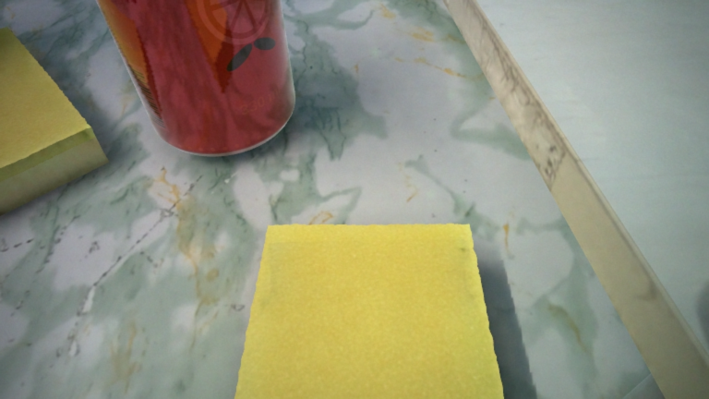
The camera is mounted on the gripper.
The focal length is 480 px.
> Please report the distance between the lens and the point at <450, 245>.
[a] 151 millimeters [b] 75 millimeters [c] 37 millimeters [d] 18 millimeters
[a]
> Please report the distance between the lens and the point at <115, 283>.
[a] 170 millimeters [b] 84 millimeters [c] 690 millimeters [d] 342 millimeters
[a]
> Please report the distance between the lens and the point at <655, 72>.
[a] 437 millimeters [b] 243 millimeters [c] 135 millimeters
[c]
